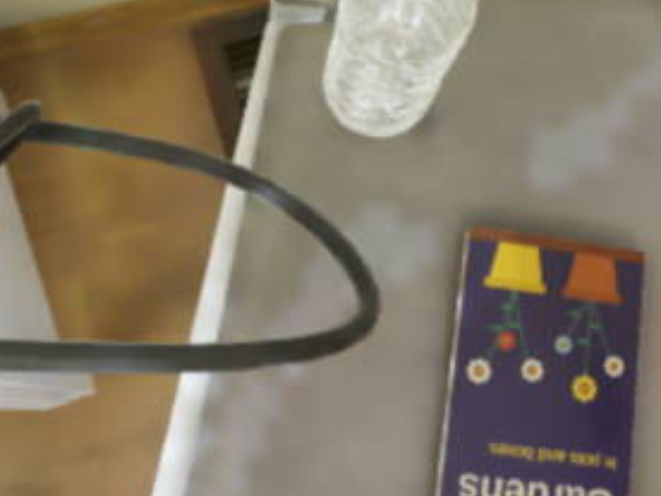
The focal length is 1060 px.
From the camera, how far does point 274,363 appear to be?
0.19 m

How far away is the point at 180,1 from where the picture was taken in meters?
1.12

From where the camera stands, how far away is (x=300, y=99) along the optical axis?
61.9 cm

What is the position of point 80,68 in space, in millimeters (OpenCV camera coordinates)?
(-256, -187, 1122)

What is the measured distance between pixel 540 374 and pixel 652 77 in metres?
0.20

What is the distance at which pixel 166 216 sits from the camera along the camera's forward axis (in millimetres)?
1102

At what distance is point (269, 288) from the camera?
59.8cm

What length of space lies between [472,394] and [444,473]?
1.71 inches

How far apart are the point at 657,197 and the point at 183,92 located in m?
0.63

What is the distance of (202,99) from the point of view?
1125 millimetres

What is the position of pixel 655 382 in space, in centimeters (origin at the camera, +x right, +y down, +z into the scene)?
(18.8, 7.8, 59.9)

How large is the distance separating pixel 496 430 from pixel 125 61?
2.302ft

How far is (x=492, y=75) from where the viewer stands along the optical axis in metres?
0.63

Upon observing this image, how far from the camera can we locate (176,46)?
3.714 feet
